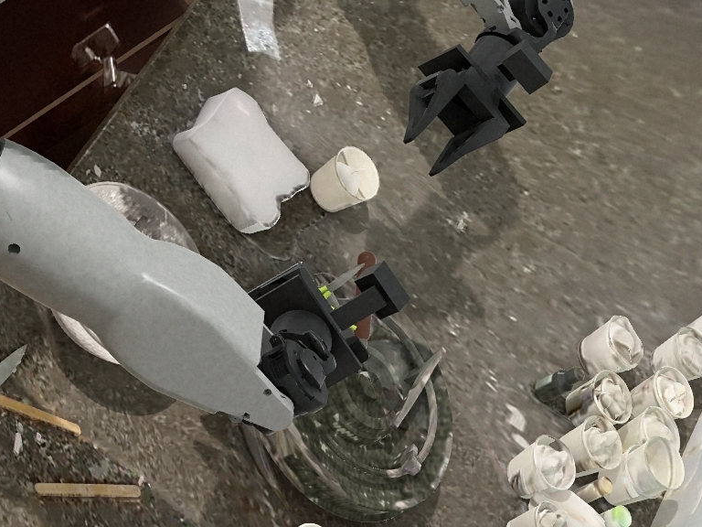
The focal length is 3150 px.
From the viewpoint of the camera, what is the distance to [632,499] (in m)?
3.29

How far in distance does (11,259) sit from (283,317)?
0.998 ft

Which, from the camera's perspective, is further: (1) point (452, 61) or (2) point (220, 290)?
(1) point (452, 61)

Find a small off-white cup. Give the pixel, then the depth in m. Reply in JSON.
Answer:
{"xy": [332, 189], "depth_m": 3.156}

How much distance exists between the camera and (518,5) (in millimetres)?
3086

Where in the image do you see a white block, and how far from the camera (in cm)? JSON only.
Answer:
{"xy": [252, 194], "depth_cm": 307.5}

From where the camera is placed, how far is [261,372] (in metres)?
2.64

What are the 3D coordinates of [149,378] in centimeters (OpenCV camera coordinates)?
(-16.9, 9.6, 263.7)

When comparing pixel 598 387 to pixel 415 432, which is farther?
pixel 598 387

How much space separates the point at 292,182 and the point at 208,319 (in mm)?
531

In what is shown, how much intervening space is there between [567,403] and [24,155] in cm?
91.9

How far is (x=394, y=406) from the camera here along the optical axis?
3.04m

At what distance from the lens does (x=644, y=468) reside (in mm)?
3262

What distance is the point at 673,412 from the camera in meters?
3.38

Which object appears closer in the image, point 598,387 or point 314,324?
point 314,324

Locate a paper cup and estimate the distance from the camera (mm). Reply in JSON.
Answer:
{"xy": [686, 350], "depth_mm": 3428}

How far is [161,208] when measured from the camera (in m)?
2.94

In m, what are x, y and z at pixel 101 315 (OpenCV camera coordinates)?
(-0.207, 0.043, 2.612)

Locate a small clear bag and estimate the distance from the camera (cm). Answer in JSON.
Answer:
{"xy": [256, 30], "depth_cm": 321.3}

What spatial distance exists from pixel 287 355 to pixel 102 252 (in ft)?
0.62

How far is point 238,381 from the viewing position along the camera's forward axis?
263.6cm
